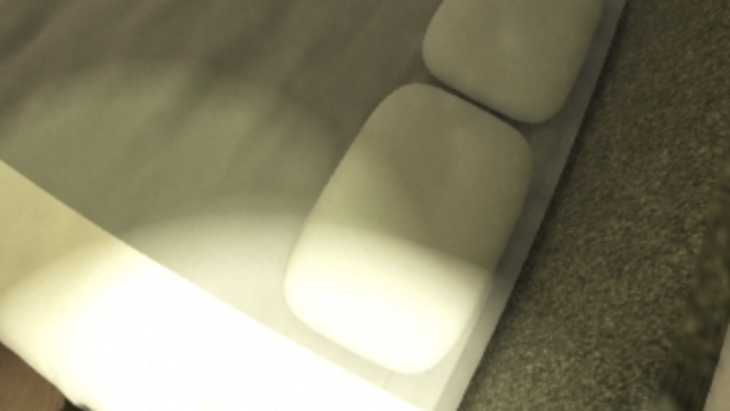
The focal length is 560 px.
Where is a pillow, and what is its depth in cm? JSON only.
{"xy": [362, 262], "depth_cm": 114.1}
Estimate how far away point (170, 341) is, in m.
1.176
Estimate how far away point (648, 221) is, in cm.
90.3
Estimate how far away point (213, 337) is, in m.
1.189
